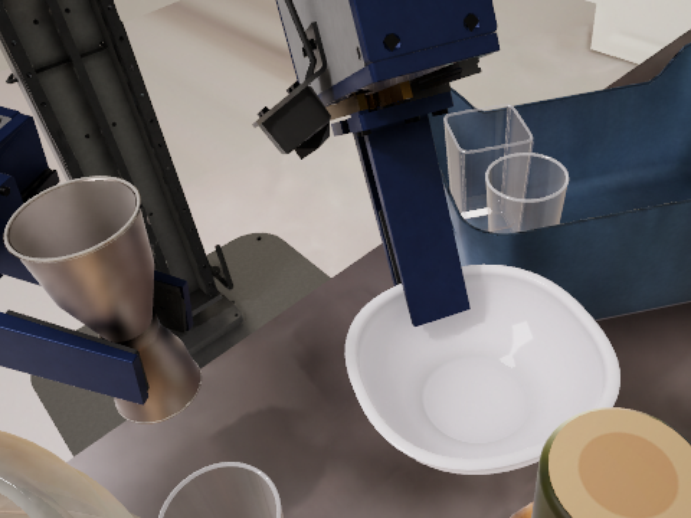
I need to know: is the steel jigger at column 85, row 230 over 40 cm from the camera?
No

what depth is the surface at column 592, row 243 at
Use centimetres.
35.7 cm

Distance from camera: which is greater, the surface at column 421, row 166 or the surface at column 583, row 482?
The surface at column 421, row 166

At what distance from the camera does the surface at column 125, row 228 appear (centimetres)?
20.6 cm

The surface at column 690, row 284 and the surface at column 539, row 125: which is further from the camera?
The surface at column 539, row 125

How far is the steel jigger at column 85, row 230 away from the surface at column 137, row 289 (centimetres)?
3.4 cm

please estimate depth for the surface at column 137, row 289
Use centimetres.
22.2 cm

